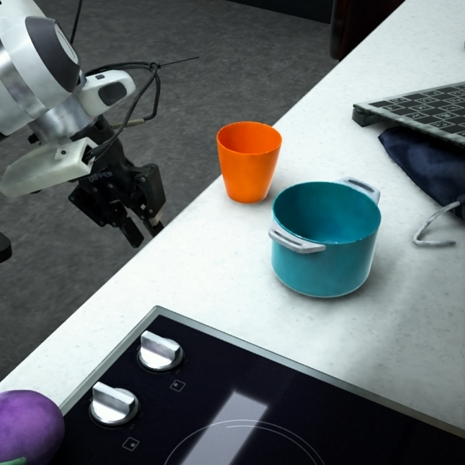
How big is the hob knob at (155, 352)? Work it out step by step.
Actual size ≈ 4.0 cm
Edge pixels: (141, 347), (180, 361)
Apparent size = √((180 - 141)² + (361 - 347)²) = 41 px
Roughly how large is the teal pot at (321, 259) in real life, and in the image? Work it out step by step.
Actual size ≈ 11.1 cm
Edge pixels: (269, 237), (377, 237)
Apparent size = 377 - 269 = 108 px
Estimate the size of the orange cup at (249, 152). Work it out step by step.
Actual size ≈ 10.1 cm
Edge pixels: (249, 121), (249, 203)
Apparent size = 203 - 121 = 82 px
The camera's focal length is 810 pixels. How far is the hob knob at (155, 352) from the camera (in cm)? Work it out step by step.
Distance = focal length · actual size / apparent size = 810 · 4.0 / 41 = 79.0 cm
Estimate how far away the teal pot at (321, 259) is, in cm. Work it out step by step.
Distance = focal length · actual size / apparent size = 810 · 11.1 / 108 = 83.2 cm
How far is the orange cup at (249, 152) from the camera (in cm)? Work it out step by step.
Distance = focal length · actual size / apparent size = 810 · 10.1 / 82 = 99.8 cm
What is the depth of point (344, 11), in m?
1.918
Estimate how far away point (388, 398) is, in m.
0.744
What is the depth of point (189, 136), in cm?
286.9
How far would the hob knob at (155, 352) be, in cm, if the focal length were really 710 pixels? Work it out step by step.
Distance = focal length · actual size / apparent size = 710 · 4.0 / 41 = 69.3 cm
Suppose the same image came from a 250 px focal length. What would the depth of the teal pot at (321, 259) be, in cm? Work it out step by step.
Distance = focal length · actual size / apparent size = 250 · 11.1 / 108 = 25.7 cm
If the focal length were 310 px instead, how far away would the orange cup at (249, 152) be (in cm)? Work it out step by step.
Distance = focal length · actual size / apparent size = 310 · 10.1 / 82 = 38.2 cm
